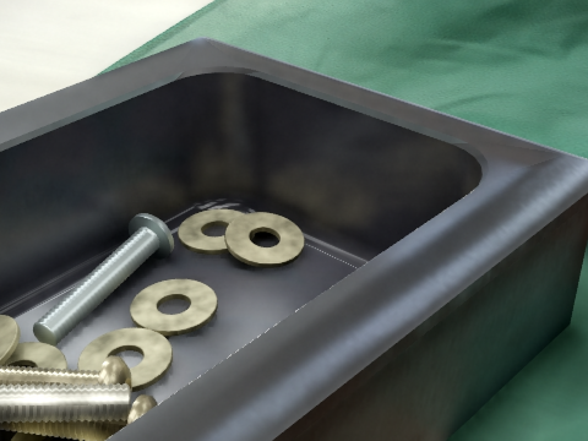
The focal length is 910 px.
Input: In this image, is the gold washer seen at (244,252) over 5 inches away from the camera? (Y/N)
Output: Y.
Input: Estimate depth: the silver bolt seen at (75,309). Roughly is fine. Don't use digits.
Output: Seven inches.
Input: Could you check which is nearer to the camera, the metal bolt seen at (3,399) or pixel (375,158)?
Output: The metal bolt seen at (3,399).
Input: Depth to pixel (145,22), please. Roughly is fine. Don't use digits.
Output: Fourteen inches.
